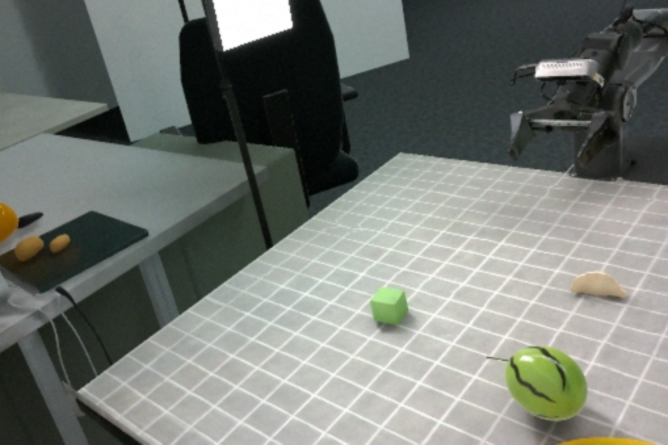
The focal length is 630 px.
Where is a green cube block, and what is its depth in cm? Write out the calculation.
Position in the image: (395, 299)
Endpoints: (386, 322), (391, 289)
Apparent size = sqrt((391 - 386)^2 + (322 - 289)^2) = 33 px
True size ≈ 4.4 cm
Distance = focal length * true size / apparent size = 630 * 4.4 / 33 = 84.0 cm
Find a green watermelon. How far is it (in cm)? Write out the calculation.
Position in the image: (551, 370)
Endpoints: (512, 397), (572, 359)
Apparent size = sqrt((572 - 512)^2 + (397 - 359)^2) = 71 px
True size ≈ 6.8 cm
Distance = focal length * true size / apparent size = 630 * 6.8 / 71 = 60.3 cm
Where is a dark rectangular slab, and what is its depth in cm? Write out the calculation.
Position in the image: (38, 273)
Endpoints: (15, 277), (125, 222)
Apparent size = sqrt((125 - 15)^2 + (277 - 222)^2) = 123 px
True size ≈ 24.6 cm
Distance = focal length * true size / apparent size = 630 * 24.6 / 123 = 126.0 cm
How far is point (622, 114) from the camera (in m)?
0.978
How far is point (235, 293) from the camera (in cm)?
97.9
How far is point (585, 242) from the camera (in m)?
0.887
